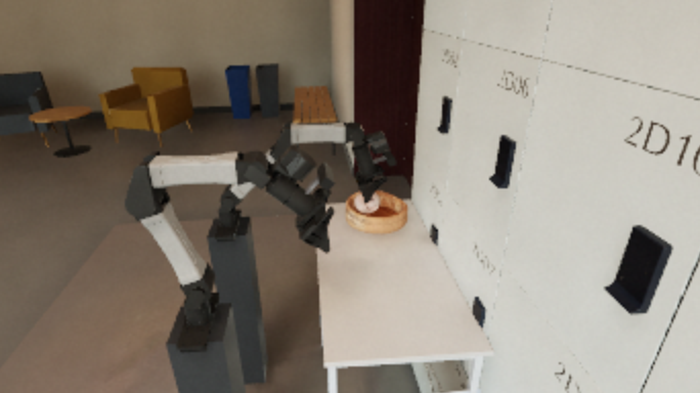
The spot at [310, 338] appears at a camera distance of 2.02 m.
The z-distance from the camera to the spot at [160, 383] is 1.76 m.
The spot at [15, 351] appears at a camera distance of 1.90 m.
